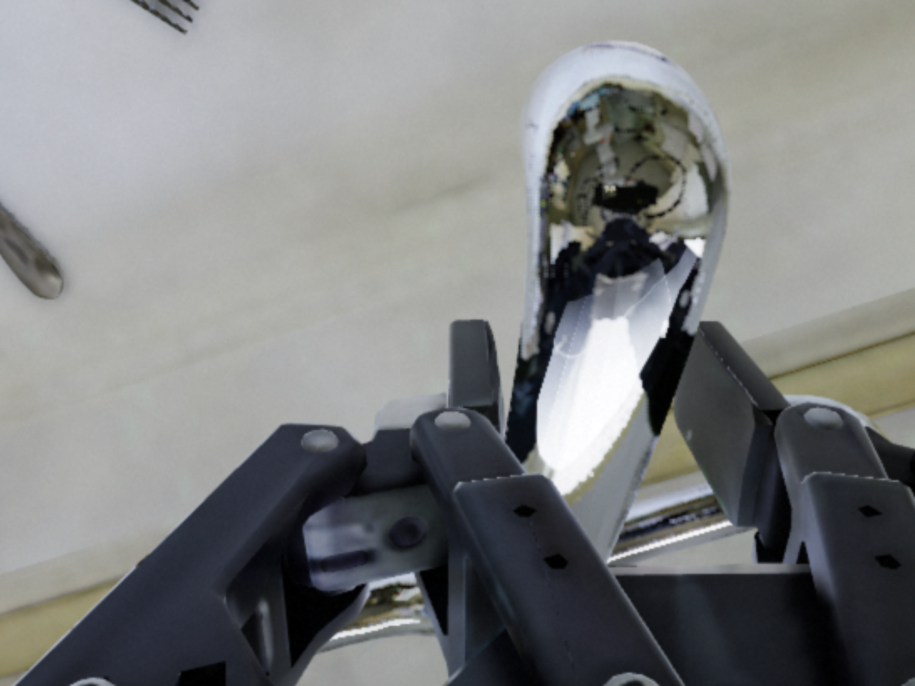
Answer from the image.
Operator: What's the along-axis gap between the gripper tips and the metal utensil at (12, 241) in cm? Reply in plain English.
Robot: 33.0 centimeters or so.
Operator: Estimate how far from the lens the point at (129, 250) is. Measure in cm. Reply in plain English.
Robot: It's 51.2 centimeters away.
Operator: Would the gripper still be short of the point at (51, 178) after advancing 20 centimeters in the direction it points?
Robot: Yes.
Operator: which way to nudge the arm for the metal utensil at (12, 241), left or right
Reply in plain English.
Robot: Easy: left.
Operator: Is the target, the point at (129, 250), left or right of where the fingers are? Reply in plain English.
Robot: Left!
